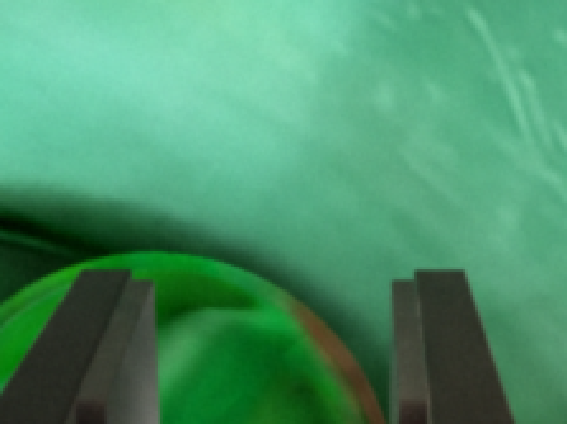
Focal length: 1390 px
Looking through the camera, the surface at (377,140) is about 10 inches away.
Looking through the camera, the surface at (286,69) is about 10 inches away.
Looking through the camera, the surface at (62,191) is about 12 inches away.
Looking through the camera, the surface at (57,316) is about 7 inches away.
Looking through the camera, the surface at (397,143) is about 10 inches away.
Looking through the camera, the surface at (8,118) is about 11 inches away.
